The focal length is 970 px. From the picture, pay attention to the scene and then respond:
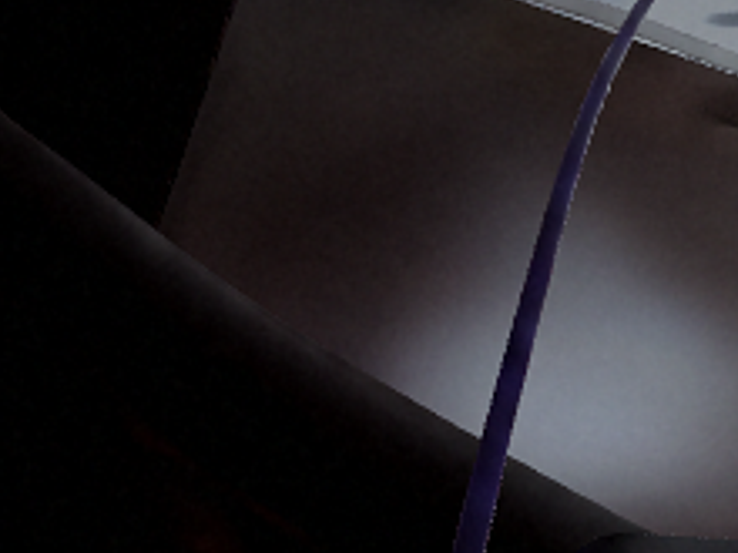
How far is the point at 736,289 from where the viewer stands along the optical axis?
693 mm

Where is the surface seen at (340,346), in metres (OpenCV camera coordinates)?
(-0.026, 0.063, 0.851)

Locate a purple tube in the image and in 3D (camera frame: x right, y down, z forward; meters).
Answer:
[494, 430], at (0.019, 0.024, 0.148)

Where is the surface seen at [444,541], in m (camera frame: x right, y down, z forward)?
(0.028, 0.100, 0.358)

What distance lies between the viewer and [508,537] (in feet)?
1.233

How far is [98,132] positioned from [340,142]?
0.249 meters

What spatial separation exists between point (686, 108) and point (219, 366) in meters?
0.446

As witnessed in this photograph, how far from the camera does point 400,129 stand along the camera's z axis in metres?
0.828

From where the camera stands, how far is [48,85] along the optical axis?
86.7 centimetres

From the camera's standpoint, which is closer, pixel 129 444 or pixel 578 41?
pixel 129 444

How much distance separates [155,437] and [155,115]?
25.08 inches

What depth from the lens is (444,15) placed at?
812 millimetres

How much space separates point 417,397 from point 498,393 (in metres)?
0.663

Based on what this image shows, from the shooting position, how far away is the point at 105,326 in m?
0.414

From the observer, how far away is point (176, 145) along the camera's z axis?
0.940m

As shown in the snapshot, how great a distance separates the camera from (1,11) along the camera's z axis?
31.48 inches
